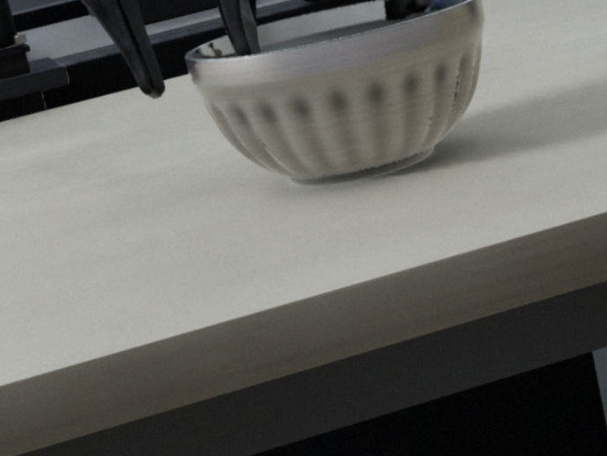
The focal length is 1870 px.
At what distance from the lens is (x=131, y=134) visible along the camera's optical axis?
3.648 feet

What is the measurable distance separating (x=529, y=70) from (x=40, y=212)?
28.2 cm

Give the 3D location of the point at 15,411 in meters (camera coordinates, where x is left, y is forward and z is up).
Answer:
(0.097, 0.627, -0.061)

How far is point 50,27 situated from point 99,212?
1.17m

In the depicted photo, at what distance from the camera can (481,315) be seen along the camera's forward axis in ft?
2.19

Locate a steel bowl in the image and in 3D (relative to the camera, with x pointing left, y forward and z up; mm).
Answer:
[353,67], at (-21, 782, 67)

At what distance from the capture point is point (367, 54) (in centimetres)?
78.1

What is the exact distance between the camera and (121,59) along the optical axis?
1.41 metres

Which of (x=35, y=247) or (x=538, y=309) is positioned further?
(x=35, y=247)

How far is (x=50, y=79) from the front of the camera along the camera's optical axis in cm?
130.4

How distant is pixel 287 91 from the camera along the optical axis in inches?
31.10

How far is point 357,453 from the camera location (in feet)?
5.45

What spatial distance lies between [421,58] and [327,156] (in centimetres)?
6.0

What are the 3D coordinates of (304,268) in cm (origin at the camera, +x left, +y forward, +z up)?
(0.0, 69.0, -1.5)

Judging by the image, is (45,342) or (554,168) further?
(554,168)

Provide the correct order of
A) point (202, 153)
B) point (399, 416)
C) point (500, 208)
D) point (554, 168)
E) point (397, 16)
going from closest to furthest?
point (500, 208) < point (554, 168) < point (397, 16) < point (202, 153) < point (399, 416)

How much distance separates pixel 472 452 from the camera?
168.9cm

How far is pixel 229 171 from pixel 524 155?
177mm
